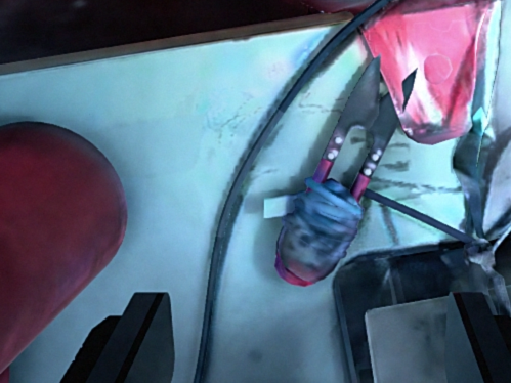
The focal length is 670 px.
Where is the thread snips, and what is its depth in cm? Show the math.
Position in the image: (314, 226)
Opposite edges: (274, 266), (395, 110)
Span in pixels = √((395 - 274)² + (266 - 110)²) = 197 px
Real span ≈ 9.3 cm
Depth = focal length · real span / span in pixels = 670 · 9.3 / 197 = 31.6 cm
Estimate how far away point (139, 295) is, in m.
0.142
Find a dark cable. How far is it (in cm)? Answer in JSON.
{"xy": [245, 165], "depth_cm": 31.5}
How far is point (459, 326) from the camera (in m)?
0.136
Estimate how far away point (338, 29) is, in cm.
30.1
